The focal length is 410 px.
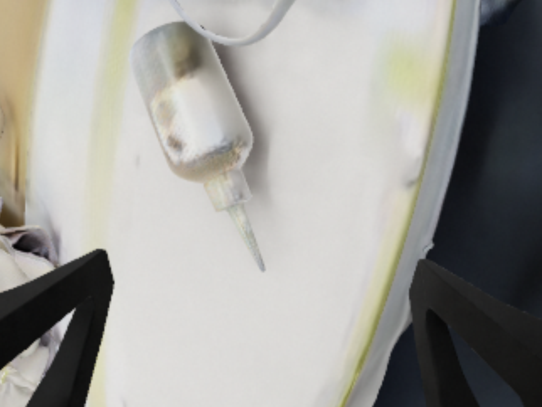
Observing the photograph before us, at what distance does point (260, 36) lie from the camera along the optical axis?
22.0cm

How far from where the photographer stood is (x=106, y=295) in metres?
0.112

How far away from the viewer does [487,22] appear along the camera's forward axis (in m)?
0.518

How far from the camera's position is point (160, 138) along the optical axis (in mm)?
255

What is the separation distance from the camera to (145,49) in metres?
0.245

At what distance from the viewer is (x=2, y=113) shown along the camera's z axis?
42.0 centimetres

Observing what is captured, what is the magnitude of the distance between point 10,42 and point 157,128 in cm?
33.3

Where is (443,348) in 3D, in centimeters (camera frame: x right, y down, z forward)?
(4.5, 4.0, 9.9)

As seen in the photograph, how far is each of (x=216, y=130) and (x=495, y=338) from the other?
202 mm

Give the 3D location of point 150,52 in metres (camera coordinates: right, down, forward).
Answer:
(-0.078, -0.096, 0.244)

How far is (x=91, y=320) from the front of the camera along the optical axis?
10.2 centimetres

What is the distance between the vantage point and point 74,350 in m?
0.096
